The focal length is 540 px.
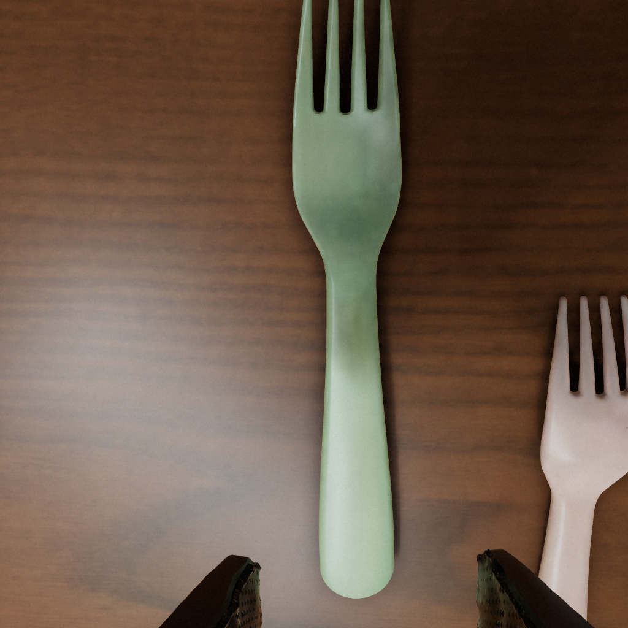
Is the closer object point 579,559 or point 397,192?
point 397,192

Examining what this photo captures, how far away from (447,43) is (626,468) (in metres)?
0.12

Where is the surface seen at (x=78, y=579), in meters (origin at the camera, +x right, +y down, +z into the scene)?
(-0.075, 0.084, 0.171)

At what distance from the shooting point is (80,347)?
14.9cm

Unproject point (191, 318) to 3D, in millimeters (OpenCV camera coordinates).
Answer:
(-33, 1, 145)

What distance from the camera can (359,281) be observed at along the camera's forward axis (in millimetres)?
129

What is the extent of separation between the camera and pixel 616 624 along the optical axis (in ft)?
0.56

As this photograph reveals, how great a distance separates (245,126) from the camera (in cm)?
13.1

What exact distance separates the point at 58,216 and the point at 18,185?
12 millimetres

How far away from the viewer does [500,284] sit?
0.459 feet

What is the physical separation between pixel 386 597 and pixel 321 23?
0.16 m

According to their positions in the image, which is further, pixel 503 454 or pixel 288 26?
pixel 503 454

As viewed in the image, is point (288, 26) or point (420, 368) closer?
point (288, 26)

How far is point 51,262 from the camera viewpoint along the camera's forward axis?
142 mm

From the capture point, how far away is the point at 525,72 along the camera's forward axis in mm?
125

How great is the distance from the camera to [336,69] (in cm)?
11.7

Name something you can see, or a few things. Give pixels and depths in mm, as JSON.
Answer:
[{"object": "light green fork", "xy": [328, 176], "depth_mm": 130}, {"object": "pale pink fork", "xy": [597, 429], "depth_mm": 136}]

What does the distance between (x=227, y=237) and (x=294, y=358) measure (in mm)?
37
